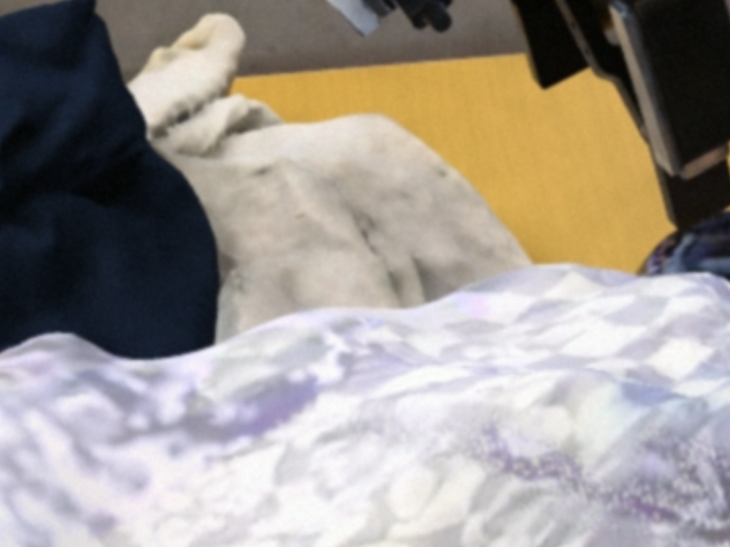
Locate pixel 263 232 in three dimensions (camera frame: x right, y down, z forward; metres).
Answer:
(-0.034, -0.014, 1.210)

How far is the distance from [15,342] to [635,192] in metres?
0.300

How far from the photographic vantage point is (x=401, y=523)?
0.934 m

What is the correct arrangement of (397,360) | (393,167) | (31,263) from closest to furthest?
(397,360), (31,263), (393,167)

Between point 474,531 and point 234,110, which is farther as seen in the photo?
point 234,110

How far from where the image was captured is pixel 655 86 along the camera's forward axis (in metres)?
1.071

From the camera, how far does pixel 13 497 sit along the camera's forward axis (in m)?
0.941

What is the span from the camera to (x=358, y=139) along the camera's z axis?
126.4 cm

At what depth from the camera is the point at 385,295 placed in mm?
1192

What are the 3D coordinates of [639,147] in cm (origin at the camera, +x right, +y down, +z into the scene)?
(10.3, -4.7, 135.9)

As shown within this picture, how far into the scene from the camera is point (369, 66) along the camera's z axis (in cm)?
141.3

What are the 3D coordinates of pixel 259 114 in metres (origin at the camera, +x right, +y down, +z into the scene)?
(-0.038, -0.056, 1.289)

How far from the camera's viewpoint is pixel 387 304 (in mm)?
1191

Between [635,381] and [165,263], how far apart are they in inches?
11.19

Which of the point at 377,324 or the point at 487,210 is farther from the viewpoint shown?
the point at 487,210

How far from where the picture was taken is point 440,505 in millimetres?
934

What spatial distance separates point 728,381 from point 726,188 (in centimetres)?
21.1

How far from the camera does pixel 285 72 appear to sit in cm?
141.1

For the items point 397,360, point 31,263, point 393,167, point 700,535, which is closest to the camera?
point 700,535

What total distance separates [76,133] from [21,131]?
18 mm

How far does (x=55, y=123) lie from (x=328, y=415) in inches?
9.10

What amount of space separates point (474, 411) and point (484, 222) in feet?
1.053

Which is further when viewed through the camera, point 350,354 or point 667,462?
point 350,354
